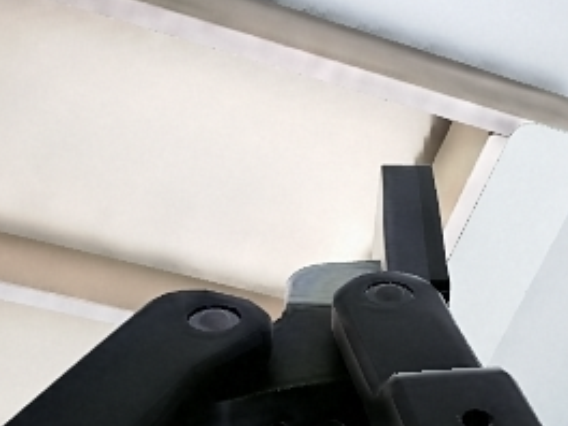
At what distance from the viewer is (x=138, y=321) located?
120 mm

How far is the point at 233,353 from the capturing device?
0.116 m

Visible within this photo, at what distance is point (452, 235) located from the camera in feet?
1.087

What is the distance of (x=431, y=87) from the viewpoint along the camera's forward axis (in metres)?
0.310

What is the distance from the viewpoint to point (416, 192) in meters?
0.157

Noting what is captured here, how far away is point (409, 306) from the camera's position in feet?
0.405

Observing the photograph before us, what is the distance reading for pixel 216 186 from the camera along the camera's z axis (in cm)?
34.2

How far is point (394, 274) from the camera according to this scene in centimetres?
13.0
